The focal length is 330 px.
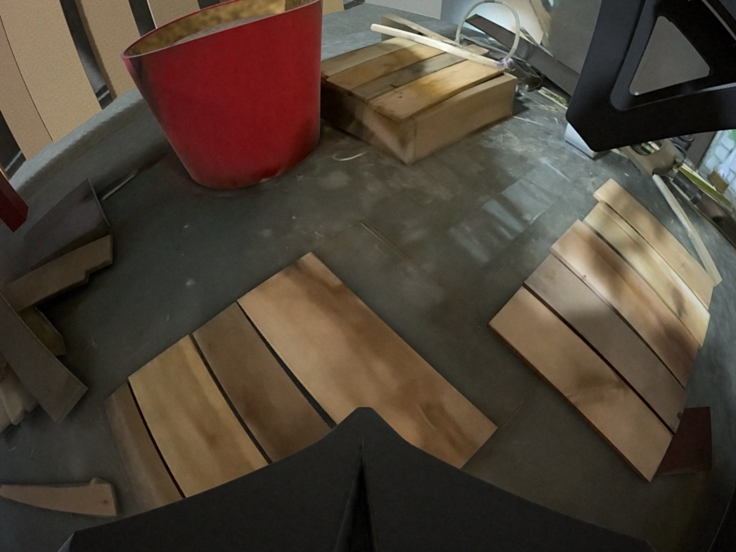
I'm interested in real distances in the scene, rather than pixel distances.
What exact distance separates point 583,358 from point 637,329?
85 millimetres

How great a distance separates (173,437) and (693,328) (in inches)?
20.77

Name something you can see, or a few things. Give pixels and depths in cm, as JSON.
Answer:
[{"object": "wooden offcut", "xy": [22, 288], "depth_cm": 25.5}, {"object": "pale stick", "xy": [376, 28], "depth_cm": 46.1}, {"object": "wooden crate", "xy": [462, 111], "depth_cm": 36.3}, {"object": "light wooden slat", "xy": [590, 384], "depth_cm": 22.0}]

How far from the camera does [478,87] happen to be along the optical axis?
36.5cm

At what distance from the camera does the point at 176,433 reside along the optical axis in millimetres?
205

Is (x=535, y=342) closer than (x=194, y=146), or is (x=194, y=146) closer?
(x=535, y=342)

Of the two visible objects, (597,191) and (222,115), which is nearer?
(222,115)

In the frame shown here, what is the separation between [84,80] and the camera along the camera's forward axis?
1.608 feet

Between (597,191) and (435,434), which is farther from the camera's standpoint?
(597,191)

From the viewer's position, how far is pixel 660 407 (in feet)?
0.653

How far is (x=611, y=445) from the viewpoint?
0.192m

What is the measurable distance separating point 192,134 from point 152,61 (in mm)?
92

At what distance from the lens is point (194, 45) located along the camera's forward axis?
7.58 inches

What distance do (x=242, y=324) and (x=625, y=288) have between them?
0.376 metres

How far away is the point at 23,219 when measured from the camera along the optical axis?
1.163 feet

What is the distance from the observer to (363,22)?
30.22 inches

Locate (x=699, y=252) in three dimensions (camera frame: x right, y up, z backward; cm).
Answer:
(47.9, 3.4, -29.8)

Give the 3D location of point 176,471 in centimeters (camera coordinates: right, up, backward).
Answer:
(-14.6, -14.8, -18.8)
